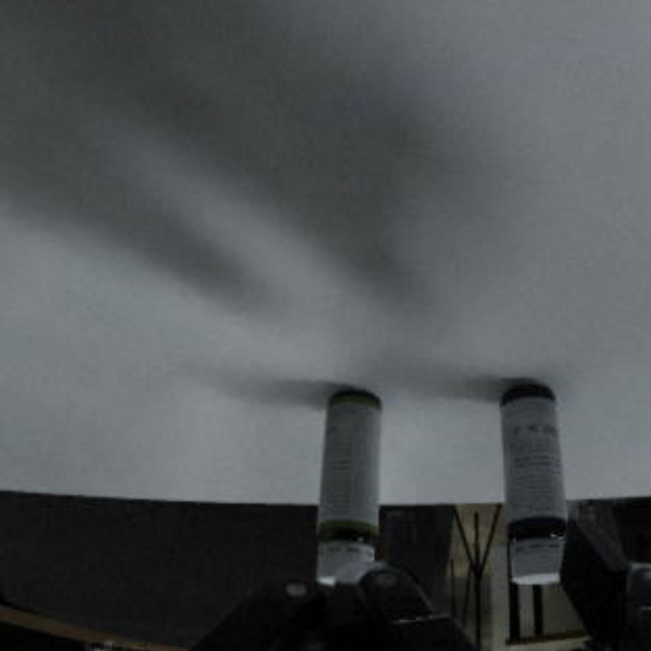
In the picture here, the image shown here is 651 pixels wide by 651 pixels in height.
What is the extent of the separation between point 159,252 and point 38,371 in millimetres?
118

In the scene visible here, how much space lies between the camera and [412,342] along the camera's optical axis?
210mm

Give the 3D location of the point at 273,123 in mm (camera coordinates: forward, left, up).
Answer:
(138, 13, 49)

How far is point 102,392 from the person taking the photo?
0.869 ft

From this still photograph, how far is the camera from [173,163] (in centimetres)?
15.0

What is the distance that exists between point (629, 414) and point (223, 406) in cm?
18.8

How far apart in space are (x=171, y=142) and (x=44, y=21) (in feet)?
0.152

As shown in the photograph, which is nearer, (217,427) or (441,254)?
(441,254)

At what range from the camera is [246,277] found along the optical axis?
188 millimetres

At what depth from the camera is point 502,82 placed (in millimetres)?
120

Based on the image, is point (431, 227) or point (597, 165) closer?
point (597, 165)

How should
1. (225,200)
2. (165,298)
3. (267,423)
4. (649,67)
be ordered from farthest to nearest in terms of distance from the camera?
(267,423)
(165,298)
(225,200)
(649,67)

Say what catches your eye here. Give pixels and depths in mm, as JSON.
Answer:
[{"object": "white bottle", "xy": [545, 512], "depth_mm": 191}, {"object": "white cylinder", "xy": [342, 498], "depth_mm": 212}]

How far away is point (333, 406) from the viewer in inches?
9.38

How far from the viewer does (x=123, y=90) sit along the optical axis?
0.131 metres

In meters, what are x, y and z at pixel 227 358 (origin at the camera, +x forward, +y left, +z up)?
(0.231, 0.039, -0.013)

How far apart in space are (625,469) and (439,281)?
7.84 inches

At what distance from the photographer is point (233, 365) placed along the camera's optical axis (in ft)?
0.769
